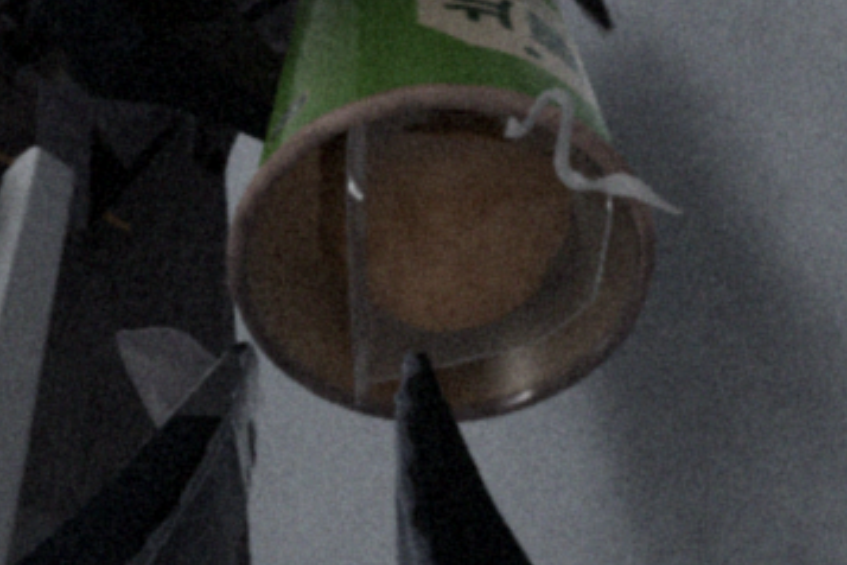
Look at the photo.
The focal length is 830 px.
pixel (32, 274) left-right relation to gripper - left
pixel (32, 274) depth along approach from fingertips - 25.8 cm
